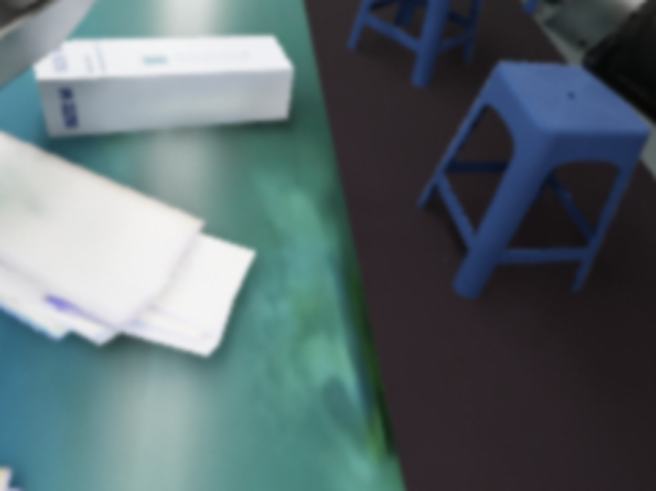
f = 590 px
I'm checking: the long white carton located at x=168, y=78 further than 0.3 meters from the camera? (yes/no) yes
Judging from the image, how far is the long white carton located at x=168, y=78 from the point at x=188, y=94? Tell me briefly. Straight line: 0.019 meters.
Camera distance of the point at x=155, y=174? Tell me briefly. About 0.411 meters.
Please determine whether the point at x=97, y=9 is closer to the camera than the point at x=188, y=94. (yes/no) no
